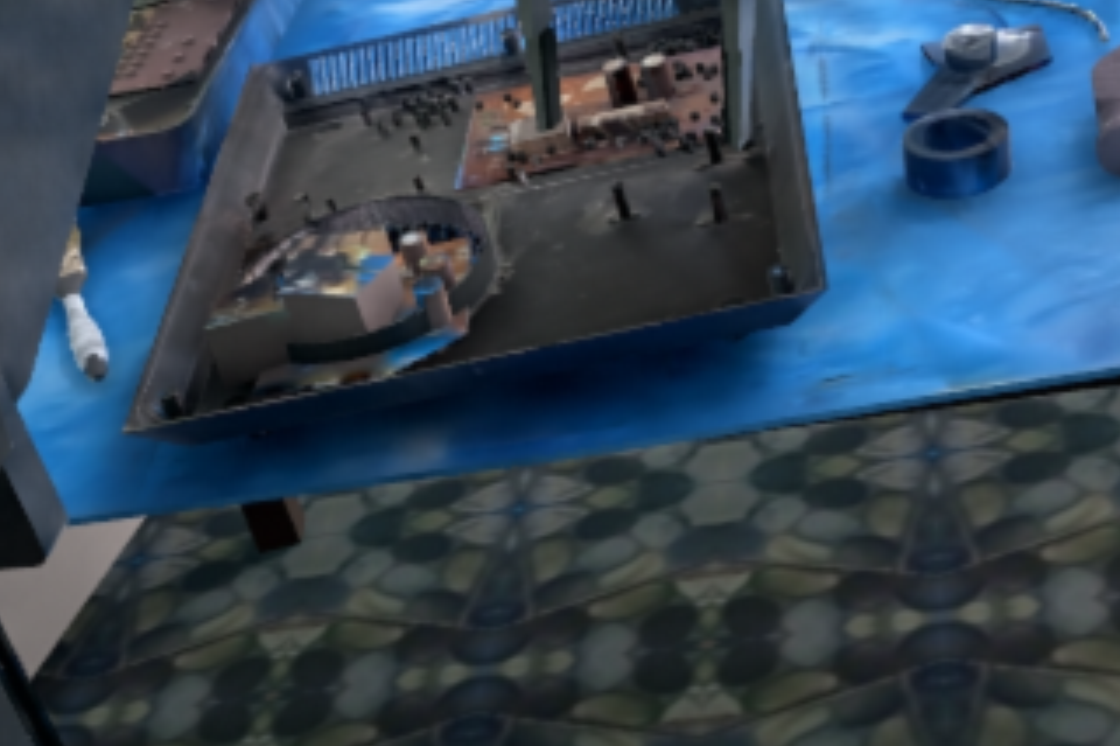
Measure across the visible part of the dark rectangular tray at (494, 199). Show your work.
Real size ≈ 30.9 cm
Edge pixels: (182, 263), (804, 136)
Apparent size = √((804 − 182)² + (263 − 136)²) = 635 px
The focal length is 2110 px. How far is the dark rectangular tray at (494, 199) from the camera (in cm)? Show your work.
Depth = focal length × real size ÷ apparent size = 2110 × 30.9 ÷ 635 = 102.7 cm
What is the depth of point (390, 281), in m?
0.966
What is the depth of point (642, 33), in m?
1.158
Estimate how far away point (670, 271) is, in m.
0.949
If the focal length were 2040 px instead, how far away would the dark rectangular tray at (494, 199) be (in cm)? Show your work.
Depth = focal length × real size ÷ apparent size = 2040 × 30.9 ÷ 635 = 99.3 cm
